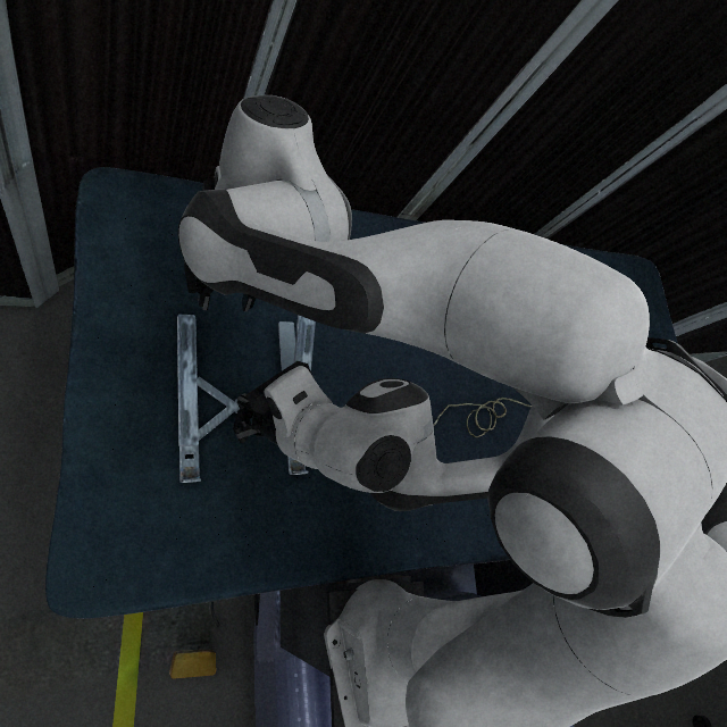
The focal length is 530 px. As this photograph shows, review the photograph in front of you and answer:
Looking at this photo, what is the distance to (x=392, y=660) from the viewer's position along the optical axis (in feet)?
2.33

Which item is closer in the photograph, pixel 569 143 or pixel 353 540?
pixel 353 540

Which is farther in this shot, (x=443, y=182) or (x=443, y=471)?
(x=443, y=182)

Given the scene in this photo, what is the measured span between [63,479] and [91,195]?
1.518 ft

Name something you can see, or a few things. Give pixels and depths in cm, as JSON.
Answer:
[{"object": "white folding laptop stand", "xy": [186, 446], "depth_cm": 82.3}]

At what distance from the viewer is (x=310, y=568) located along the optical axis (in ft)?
2.79

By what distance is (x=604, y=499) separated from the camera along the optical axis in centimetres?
29.1

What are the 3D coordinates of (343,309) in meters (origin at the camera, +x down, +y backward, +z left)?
(-0.042, -0.412, 0.015)

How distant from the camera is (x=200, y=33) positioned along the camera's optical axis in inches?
40.59

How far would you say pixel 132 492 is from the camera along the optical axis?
0.78 meters

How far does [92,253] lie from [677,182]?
168.2 centimetres

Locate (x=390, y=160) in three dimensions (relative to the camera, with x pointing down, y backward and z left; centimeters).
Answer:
(-59.8, -157.3, -7.9)

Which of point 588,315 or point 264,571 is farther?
point 264,571

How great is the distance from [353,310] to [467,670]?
1.175 ft

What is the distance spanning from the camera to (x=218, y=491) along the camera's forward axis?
828 mm

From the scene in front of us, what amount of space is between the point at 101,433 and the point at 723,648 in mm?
763

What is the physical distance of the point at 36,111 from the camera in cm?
92.2

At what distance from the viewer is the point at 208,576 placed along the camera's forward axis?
0.79 metres
